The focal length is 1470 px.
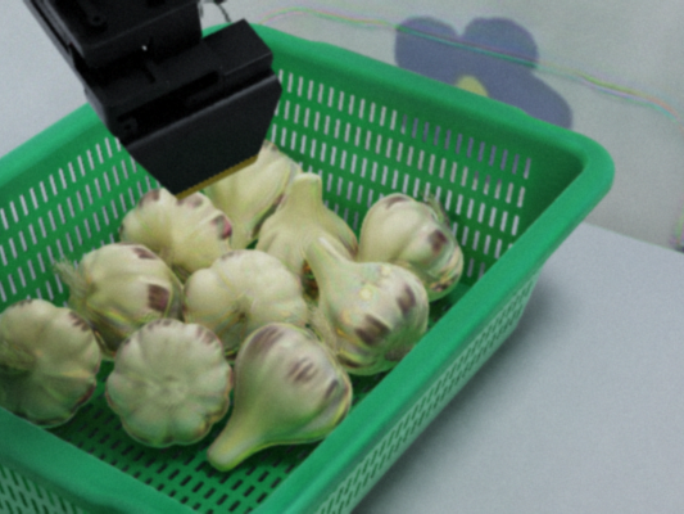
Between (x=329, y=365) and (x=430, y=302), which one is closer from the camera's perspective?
(x=329, y=365)

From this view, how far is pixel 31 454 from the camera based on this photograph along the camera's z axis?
1.946ft

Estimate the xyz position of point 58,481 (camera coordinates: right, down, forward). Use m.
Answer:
(-0.112, 0.089, 0.584)

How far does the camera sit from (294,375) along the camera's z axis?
707 mm

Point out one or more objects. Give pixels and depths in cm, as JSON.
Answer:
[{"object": "pale yellow garlic bulb", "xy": [173, 357], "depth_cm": 71.6}]

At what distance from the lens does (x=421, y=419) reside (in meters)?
0.75

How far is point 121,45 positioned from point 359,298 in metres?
0.29

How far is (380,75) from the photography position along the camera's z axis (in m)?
0.84

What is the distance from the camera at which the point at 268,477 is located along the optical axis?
728mm

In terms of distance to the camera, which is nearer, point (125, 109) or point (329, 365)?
point (125, 109)

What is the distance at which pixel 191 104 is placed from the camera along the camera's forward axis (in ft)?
1.68

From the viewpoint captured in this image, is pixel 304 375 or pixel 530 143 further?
pixel 530 143

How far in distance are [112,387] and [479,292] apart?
187 mm

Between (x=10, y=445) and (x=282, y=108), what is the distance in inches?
13.53

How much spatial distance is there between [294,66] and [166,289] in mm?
172

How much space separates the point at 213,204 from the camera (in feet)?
2.83

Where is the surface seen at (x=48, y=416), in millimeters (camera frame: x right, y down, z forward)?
(-146, 79, 732)

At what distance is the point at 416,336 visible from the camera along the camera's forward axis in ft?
2.54
